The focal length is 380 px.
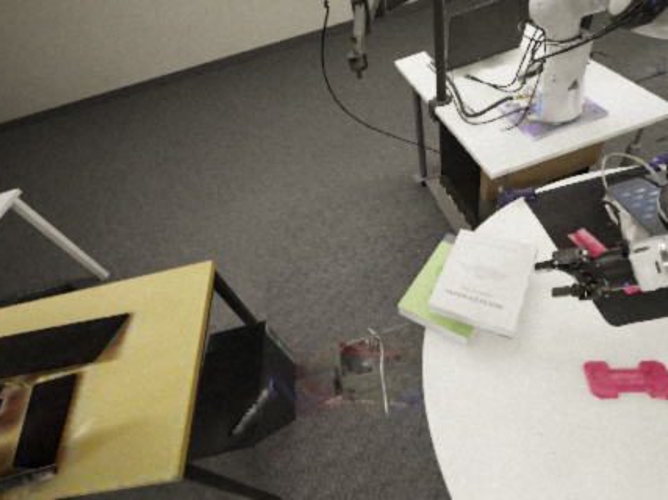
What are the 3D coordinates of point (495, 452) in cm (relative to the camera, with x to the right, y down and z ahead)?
(30.9, 37.9, 68.6)

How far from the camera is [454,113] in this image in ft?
4.397

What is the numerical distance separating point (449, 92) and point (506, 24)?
1.097ft

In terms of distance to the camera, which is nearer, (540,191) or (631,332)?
(631,332)

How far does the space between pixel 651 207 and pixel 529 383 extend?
54.0 cm

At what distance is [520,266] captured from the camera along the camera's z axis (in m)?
0.822

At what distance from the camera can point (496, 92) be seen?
135.4cm

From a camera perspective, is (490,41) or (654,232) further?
(490,41)

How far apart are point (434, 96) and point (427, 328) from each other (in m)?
0.987

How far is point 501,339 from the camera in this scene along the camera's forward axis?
812 millimetres

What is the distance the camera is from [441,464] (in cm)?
69.8

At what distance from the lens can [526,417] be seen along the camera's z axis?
0.706 metres

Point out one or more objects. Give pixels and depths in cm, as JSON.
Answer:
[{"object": "white book", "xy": [487, 292], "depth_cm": 80.3}]

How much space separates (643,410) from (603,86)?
42.55 inches

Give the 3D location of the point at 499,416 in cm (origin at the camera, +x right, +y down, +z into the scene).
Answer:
(33.4, 32.8, 72.0)

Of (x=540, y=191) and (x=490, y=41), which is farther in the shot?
(x=490, y=41)

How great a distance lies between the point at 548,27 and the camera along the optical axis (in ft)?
3.128

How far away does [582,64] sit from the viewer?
3.334ft
